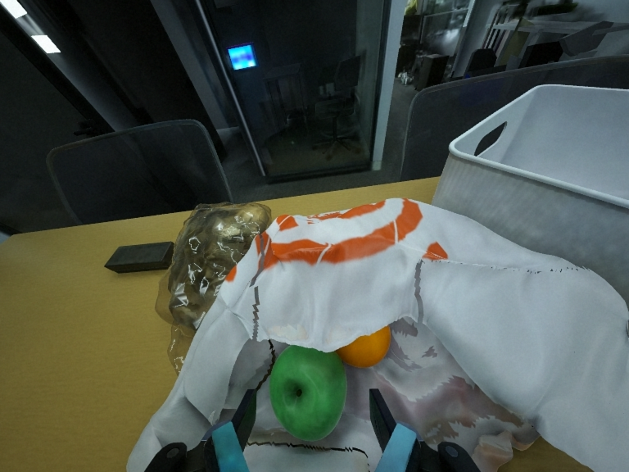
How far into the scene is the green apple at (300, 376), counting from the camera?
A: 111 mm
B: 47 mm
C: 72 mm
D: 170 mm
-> D
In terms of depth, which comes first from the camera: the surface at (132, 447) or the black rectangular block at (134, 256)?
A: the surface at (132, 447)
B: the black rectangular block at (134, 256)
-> A
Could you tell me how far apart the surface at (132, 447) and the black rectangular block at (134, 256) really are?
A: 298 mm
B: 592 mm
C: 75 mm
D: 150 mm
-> A
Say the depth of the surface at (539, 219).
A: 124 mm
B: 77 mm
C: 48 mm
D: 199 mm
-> D
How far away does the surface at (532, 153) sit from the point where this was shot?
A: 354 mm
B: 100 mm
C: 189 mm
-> A
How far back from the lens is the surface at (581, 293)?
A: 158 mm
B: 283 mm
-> A
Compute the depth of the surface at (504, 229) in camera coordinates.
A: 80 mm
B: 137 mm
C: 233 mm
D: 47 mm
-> C
